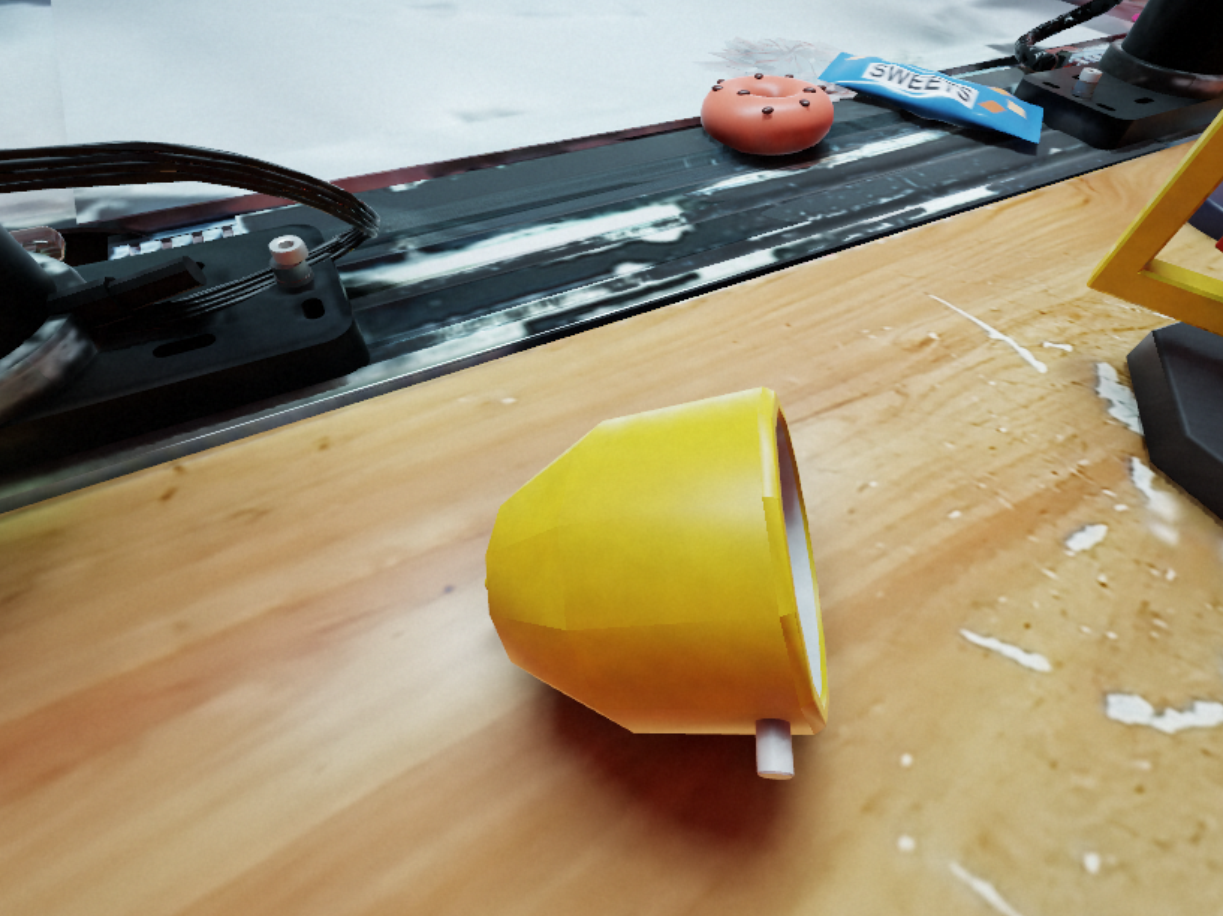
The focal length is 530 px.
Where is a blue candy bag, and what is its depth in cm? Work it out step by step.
Pixel: (889, 83)
Edges: (828, 67), (1041, 125)
Span in the image = √((1041 − 828)² + (125 − 67)²) = 221 px
Real span ≈ 12.8 cm
Distance = focal length × real span / span in the image = 530 × 12.8 / 221 = 30.7 cm
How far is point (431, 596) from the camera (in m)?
0.125
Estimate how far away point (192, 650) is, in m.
0.116
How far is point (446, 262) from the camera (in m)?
0.210
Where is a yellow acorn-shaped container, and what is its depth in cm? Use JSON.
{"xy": [632, 562], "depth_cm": 7.4}
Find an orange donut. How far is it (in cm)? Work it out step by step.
Pixel: (732, 117)
Edges: (700, 114), (833, 114)
Span in the image = 833 − 700 = 133 px
Real span ≈ 6.7 cm
Distance = focal length × real span / span in the image = 530 × 6.7 / 133 = 26.7 cm
